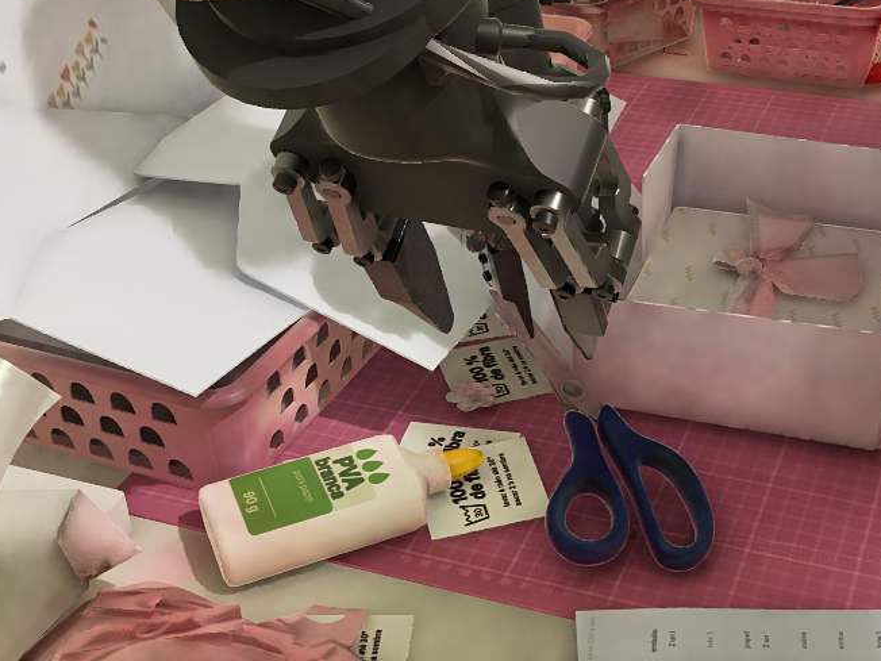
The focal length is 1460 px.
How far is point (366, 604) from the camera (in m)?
0.664
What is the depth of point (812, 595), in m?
0.658
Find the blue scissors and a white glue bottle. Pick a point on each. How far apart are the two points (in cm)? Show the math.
Blue scissors: pixel (591, 464), depth ≈ 69.9 cm
White glue bottle: pixel (333, 518), depth ≈ 67.4 cm
Difference in the image plane ≈ 12.2 cm
Depth difference = 69.9 - 67.4 = 2.5 cm
Straight-line distance = √(difference in the image plane² + depth difference²) = √(12.2² + 2.5²) = 12.5 cm
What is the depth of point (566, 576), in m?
0.673
